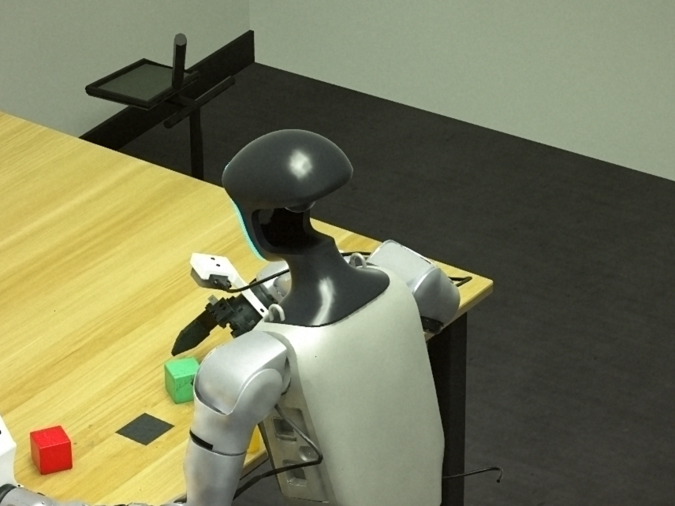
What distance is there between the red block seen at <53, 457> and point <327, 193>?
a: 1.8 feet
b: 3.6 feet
a: 1.8 feet
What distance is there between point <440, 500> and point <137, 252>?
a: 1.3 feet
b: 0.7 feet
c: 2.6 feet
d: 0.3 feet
c: 2.6 feet
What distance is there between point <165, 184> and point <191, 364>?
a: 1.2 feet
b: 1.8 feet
b: 1.8 feet
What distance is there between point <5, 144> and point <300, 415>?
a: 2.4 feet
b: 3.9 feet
b: 3.9 feet
